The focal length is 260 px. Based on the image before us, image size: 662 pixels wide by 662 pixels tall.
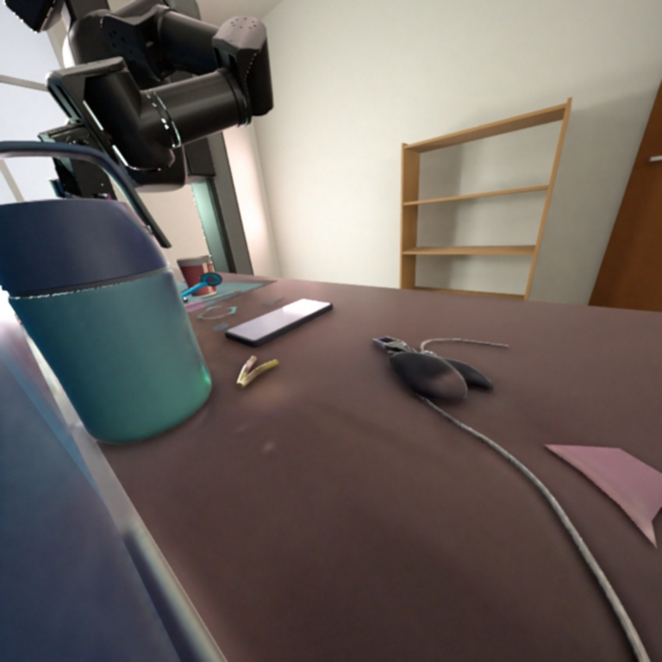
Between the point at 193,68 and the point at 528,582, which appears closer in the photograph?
the point at 528,582

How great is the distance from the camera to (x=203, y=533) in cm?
12.8

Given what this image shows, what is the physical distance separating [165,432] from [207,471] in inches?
2.41

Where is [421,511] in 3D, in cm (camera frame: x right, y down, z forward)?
(4.5, 9.1, 12.8)

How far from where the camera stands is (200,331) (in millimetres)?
389

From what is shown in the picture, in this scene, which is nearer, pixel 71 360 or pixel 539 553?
pixel 539 553

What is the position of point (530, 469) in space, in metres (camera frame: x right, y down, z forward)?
(0.111, 0.077, 0.143)

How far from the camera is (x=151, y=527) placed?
0.134m

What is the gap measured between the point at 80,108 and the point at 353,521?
21.72 inches

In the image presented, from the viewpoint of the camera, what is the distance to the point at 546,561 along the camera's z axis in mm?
106

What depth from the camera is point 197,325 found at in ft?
1.361

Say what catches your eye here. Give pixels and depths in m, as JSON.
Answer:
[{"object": "phone", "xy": [258, 326], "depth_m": 0.357}, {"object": "pink paper offcut", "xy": [625, 490], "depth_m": 0.126}, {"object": "grey cable", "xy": [603, 584], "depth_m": 0.096}]

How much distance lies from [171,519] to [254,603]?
0.213ft

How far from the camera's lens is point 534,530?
0.382ft

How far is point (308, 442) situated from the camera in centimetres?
17.5

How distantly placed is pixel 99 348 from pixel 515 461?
0.256 meters

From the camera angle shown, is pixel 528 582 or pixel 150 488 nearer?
pixel 528 582

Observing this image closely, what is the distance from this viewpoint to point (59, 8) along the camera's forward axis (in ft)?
1.940
